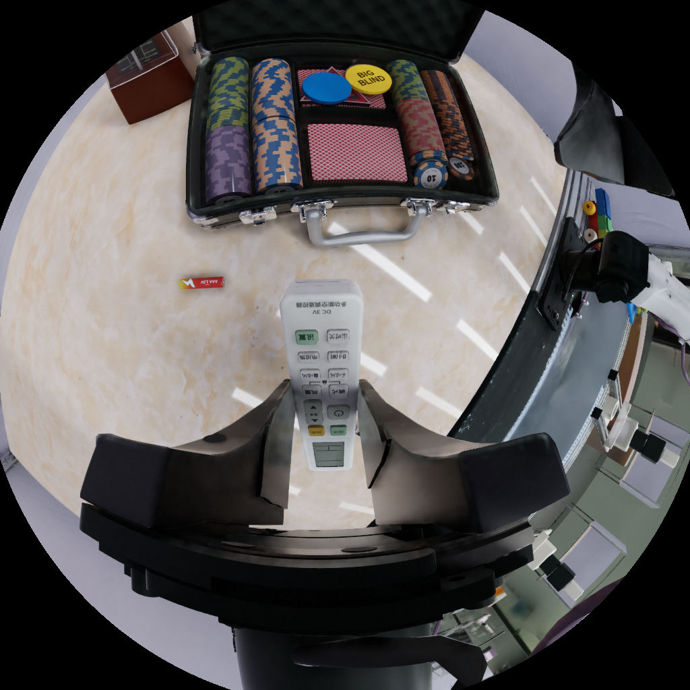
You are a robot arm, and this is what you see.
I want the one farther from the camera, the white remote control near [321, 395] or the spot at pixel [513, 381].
The spot at pixel [513, 381] is farther.
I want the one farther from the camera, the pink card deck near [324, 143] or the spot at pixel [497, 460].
The pink card deck near [324, 143] is farther.
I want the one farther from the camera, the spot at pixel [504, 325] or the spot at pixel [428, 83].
The spot at pixel [504, 325] is farther.
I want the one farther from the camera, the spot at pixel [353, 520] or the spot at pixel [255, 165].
The spot at pixel [353, 520] is farther.
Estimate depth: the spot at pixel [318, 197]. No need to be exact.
0.17 m or so.
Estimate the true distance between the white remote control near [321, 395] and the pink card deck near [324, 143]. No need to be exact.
Just about 0.21 m.
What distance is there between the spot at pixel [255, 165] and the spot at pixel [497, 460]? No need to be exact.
It's about 0.23 m.
